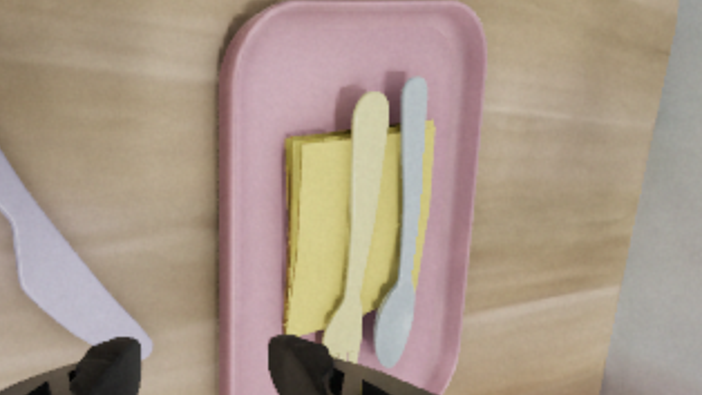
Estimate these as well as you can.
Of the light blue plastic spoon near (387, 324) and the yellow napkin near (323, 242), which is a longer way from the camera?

The light blue plastic spoon.

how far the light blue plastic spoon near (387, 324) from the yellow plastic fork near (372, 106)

Approx. 0.130 m.

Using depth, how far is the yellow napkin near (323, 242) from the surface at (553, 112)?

Approx. 0.229 m.

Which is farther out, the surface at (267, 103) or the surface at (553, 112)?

The surface at (553, 112).

